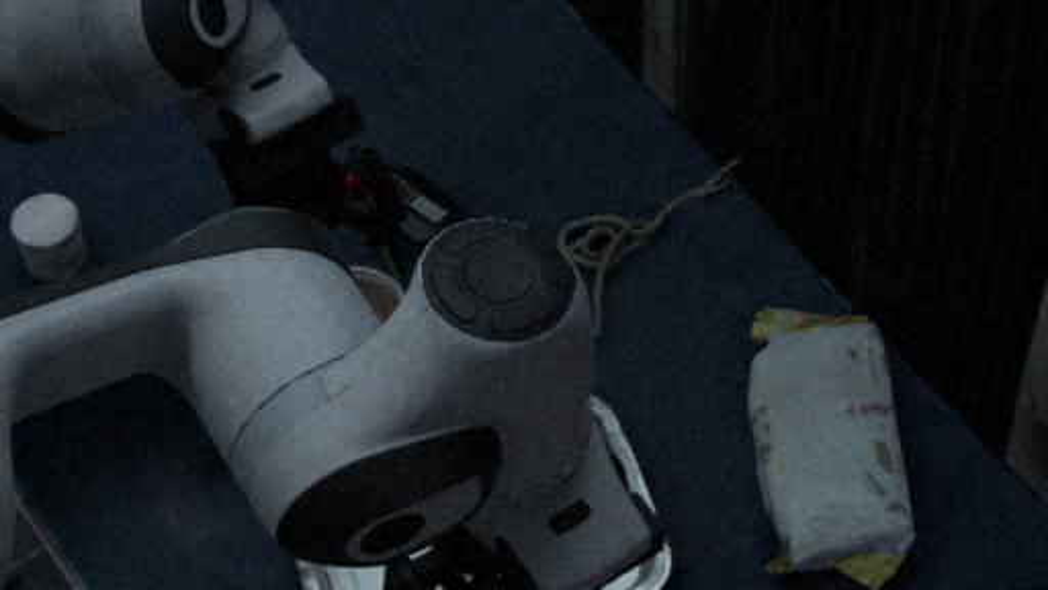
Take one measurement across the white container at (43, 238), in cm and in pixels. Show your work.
Actual size ≈ 5.0 cm
Endpoints: (18, 247), (81, 226)
Apparent size = √((81 - 18)² + (247 - 226)²) = 66 px
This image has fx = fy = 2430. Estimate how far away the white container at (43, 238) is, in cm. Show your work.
Depth = focal length · actual size / apparent size = 2430 · 5.0 / 66 = 184.1 cm
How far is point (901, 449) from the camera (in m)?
1.770
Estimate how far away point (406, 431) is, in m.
1.082
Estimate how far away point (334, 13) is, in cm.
204.3
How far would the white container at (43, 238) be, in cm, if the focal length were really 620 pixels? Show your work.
Depth = focal length · actual size / apparent size = 620 · 5.0 / 66 = 47.0 cm
